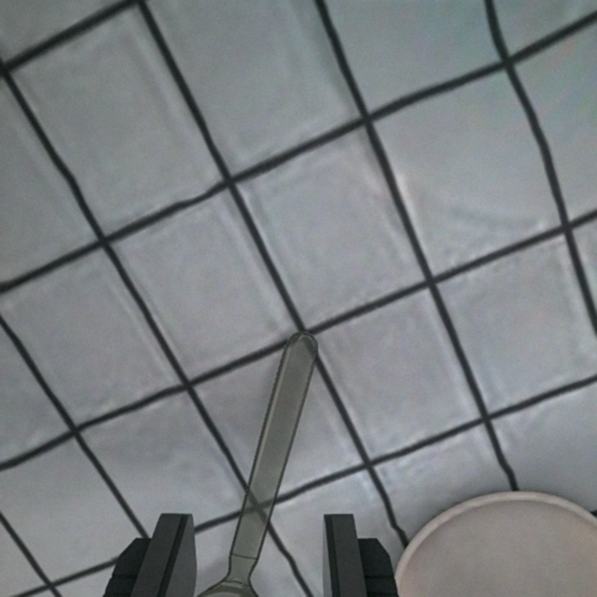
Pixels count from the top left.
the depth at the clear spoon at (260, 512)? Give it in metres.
approximately 0.167 meters
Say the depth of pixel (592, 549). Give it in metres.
approximately 0.158 meters
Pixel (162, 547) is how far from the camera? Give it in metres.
approximately 0.117 meters
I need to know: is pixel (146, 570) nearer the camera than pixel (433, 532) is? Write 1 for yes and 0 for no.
1
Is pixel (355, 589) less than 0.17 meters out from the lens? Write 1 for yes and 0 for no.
1
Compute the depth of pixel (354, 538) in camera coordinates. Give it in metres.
approximately 0.119 meters
